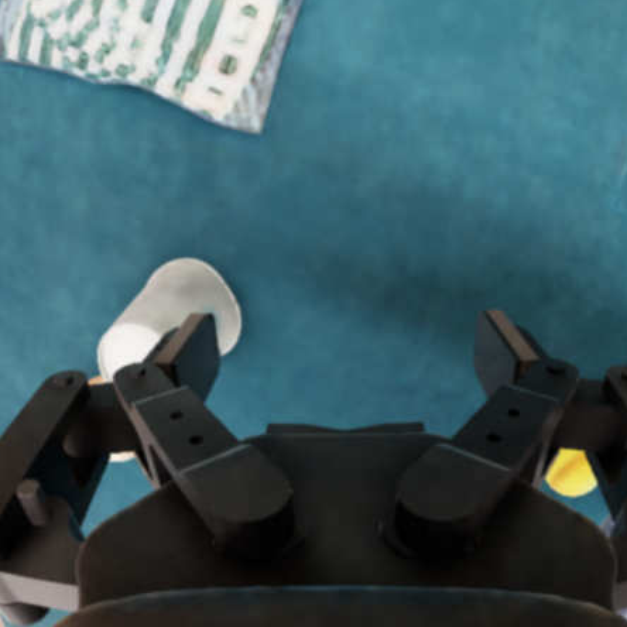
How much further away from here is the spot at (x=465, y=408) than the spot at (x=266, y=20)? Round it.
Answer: 10 cm.
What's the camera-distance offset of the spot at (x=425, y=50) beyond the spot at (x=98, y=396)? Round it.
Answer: 13 cm.
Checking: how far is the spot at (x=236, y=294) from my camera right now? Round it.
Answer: 30 cm.
